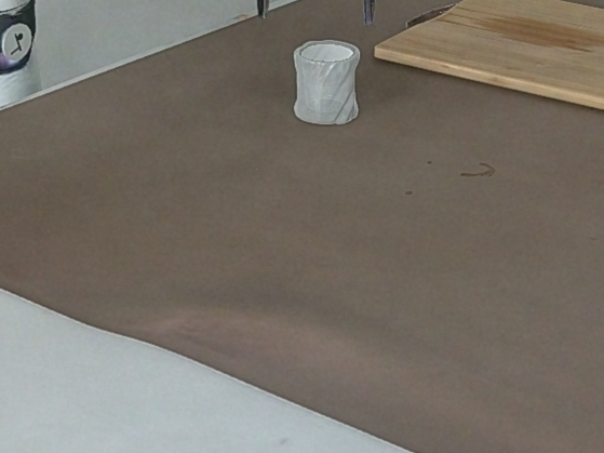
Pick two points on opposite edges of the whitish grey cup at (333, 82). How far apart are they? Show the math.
True size ≈ 5.0 cm
Opposite edges: (297, 82), (354, 82)
Size in the image = 354 − 297 = 57 px
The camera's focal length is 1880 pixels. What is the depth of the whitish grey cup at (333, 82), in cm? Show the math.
Depth = focal length × true size / size in the image = 1880 × 5.0 / 57 = 164.9 cm
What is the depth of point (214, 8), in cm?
283.1
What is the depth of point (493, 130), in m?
1.653
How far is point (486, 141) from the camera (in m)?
1.628
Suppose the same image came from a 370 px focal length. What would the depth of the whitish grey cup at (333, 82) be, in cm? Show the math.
Depth = focal length × true size / size in the image = 370 × 5.0 / 57 = 32.5 cm
